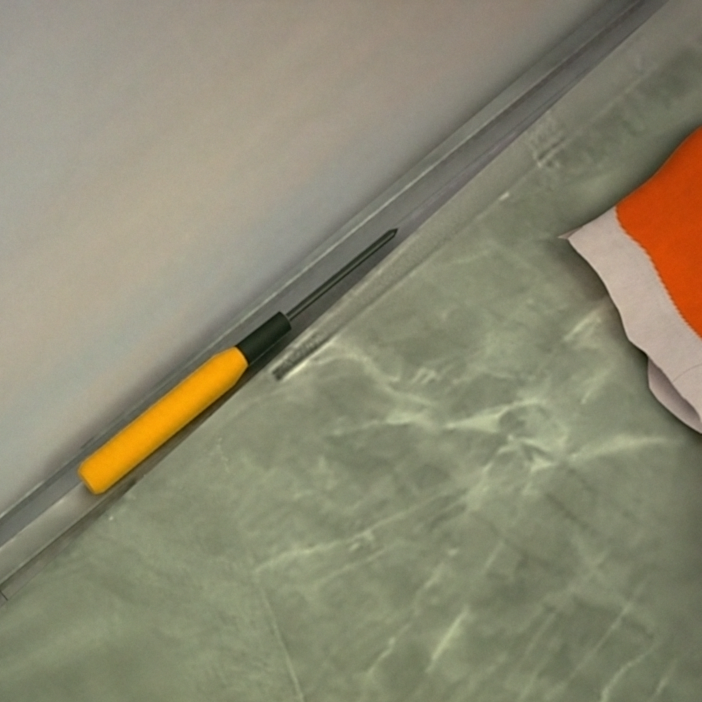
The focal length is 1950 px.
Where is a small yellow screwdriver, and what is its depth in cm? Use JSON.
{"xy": [158, 432], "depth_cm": 70.9}
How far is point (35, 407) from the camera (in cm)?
65.7
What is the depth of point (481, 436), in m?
0.707
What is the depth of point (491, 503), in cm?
69.9
